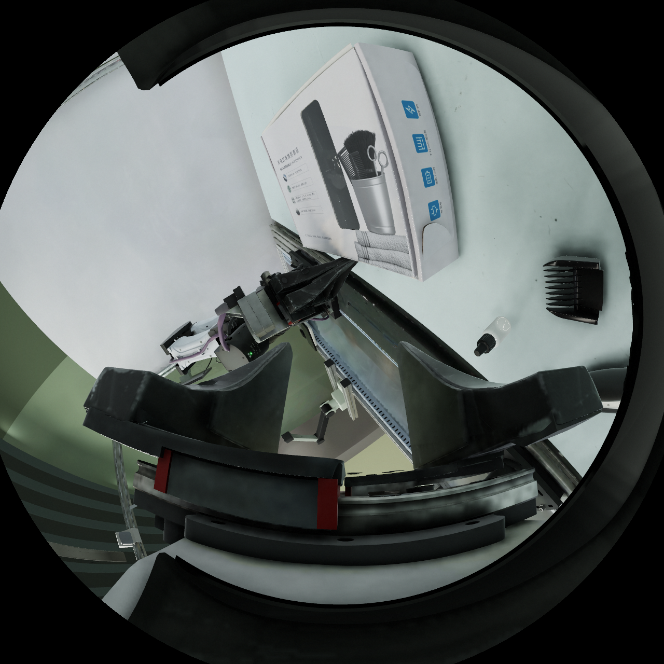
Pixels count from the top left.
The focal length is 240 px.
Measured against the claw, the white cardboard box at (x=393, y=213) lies right.
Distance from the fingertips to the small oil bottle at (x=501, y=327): 163 millimeters.
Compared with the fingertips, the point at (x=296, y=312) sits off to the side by 54 millimeters to the left.
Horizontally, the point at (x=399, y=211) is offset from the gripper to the right.
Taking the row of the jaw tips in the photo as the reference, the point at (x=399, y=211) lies above it.
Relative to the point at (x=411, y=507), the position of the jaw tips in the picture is higher.
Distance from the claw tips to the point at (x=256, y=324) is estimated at 128 millimeters.
